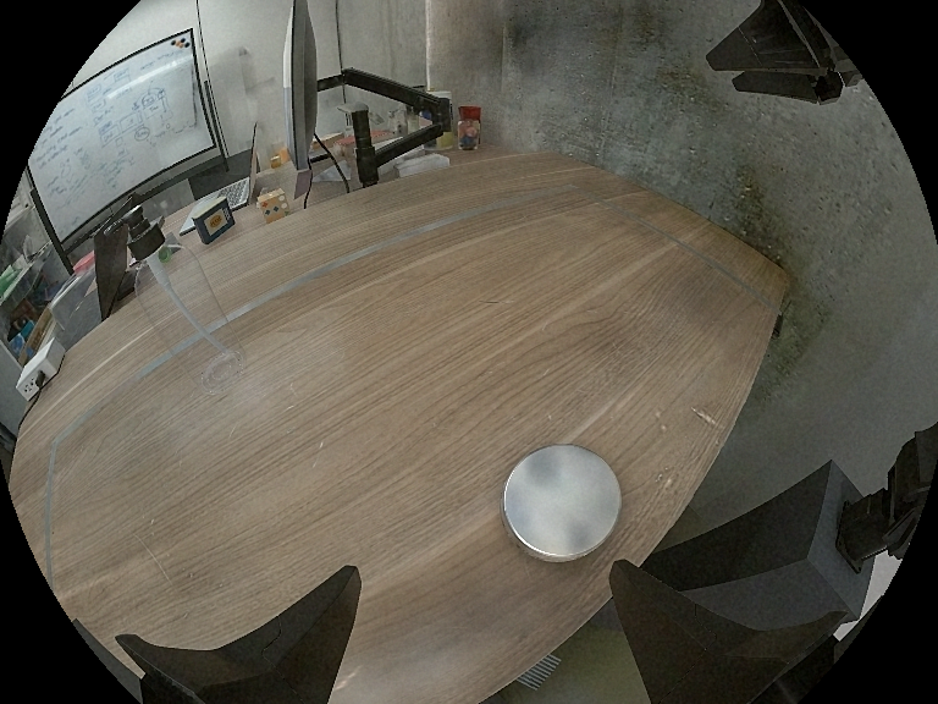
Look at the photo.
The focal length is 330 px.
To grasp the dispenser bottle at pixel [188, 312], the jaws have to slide left.
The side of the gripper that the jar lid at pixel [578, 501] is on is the right.
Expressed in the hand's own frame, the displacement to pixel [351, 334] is 12.6 cm left, 6.2 cm up and 24.1 cm forward.
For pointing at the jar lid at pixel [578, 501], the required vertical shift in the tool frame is down.
